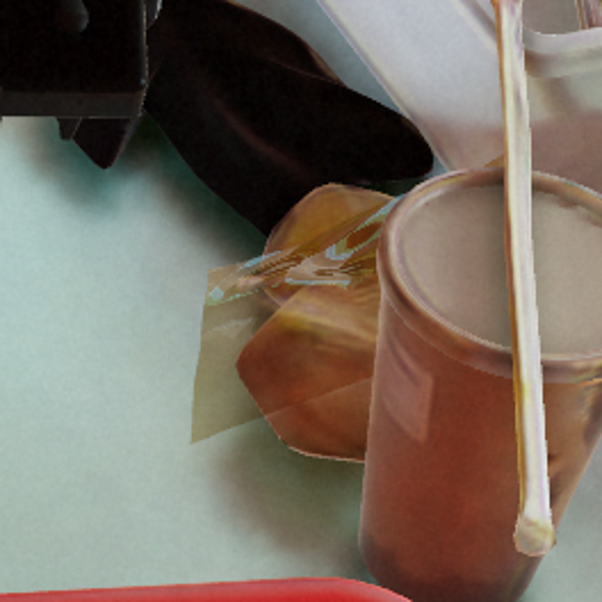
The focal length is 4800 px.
[request] Order point <197, 153> and point <548, 525> by distance to the camera: which is closest?
[reply] Pretty sure it's point <548, 525>.
[request] For this image, determine the depth of point <190, 251>.
[reply] The camera is 1.67 m from point <190, 251>.
[request] How far back from the lens is point <58, 552>?
[reply] Maybe 1.55 m.
[request] Depth check: is point <363, 67> in front of point <432, 443> from the camera's point of view? (Y/N)
[reply] N
[request] distance point <363, 67> and point <58, 552>
[reply] Somewhere around 0.29 m.
[request] Work out how far point <596, 58> is from the camera's viewpoint.
[reply] Estimated at 1.64 m.
[request] Let me check the distance from point <596, 58> to point <197, 153>.
[reply] roughly 0.15 m
